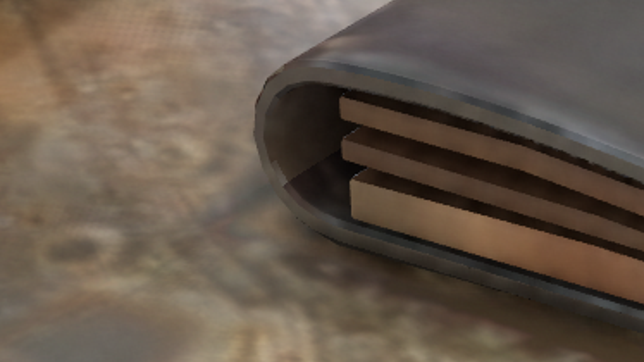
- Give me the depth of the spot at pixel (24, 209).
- around 21.8 inches
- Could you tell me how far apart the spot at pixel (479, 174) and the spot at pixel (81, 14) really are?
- around 4.1 inches
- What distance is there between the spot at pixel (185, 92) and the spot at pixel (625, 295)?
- around 3.6 inches
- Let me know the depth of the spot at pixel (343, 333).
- around 20.4 inches
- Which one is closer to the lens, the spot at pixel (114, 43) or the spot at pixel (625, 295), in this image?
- the spot at pixel (625, 295)
